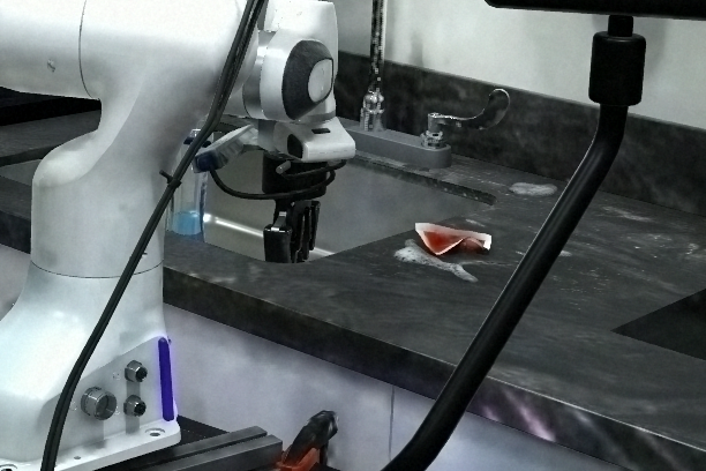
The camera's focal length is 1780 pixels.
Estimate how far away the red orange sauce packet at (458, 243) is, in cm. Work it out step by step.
Actual span ≈ 7.3 cm
Edge pixels: (421, 236), (489, 249)
Apparent span = sqrt((489 - 421)^2 + (249 - 236)^2) = 69 px
Depth = focal length * actual span / apparent span = 1780 * 7.3 / 69 = 188.3 cm
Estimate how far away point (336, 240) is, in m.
2.309
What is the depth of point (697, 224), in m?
2.071
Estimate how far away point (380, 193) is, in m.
2.259
